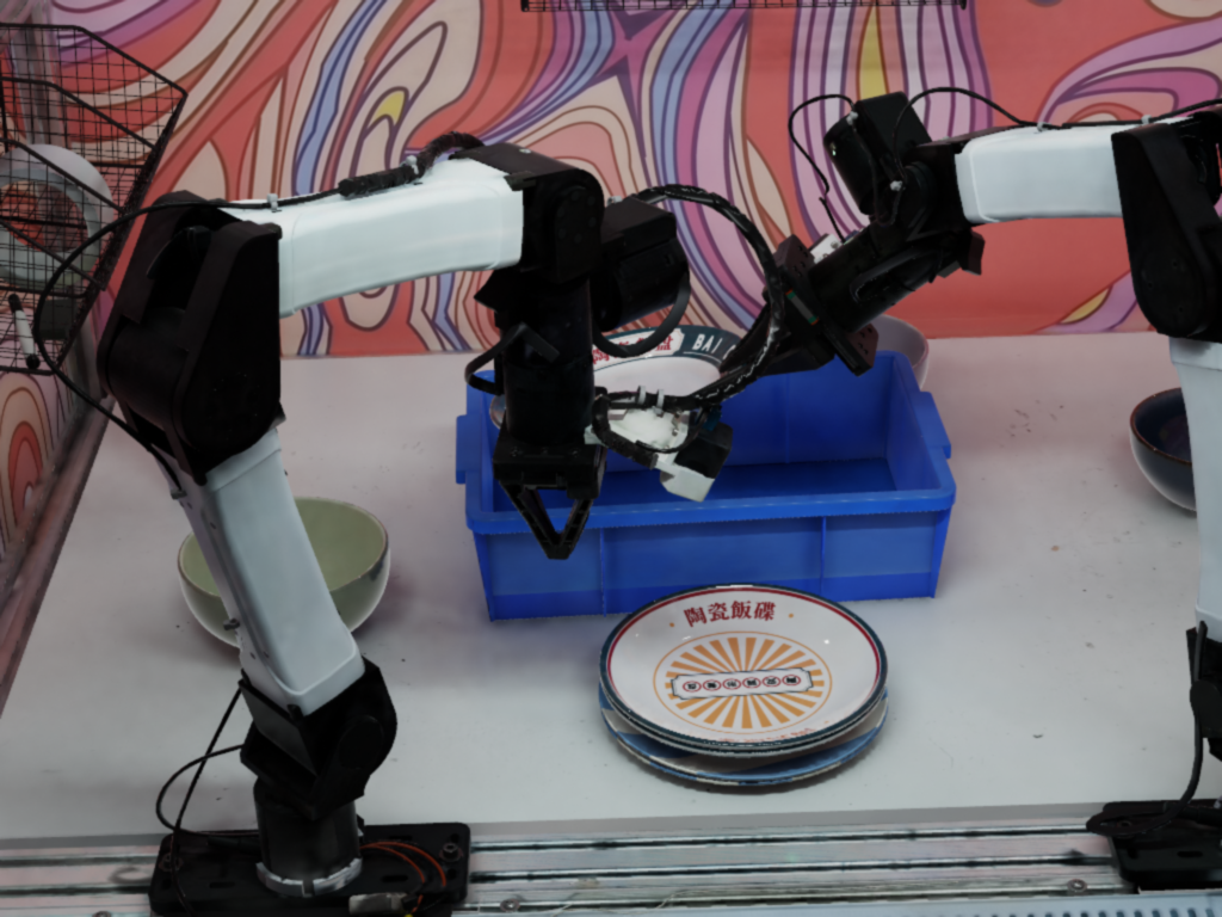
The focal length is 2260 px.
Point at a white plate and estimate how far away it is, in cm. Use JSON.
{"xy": [711, 650], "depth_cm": 161.6}
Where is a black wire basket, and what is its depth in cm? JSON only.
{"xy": [140, 197], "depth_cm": 162.7}
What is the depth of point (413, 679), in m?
1.635
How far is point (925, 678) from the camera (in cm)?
161.7
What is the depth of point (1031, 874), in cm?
143.2
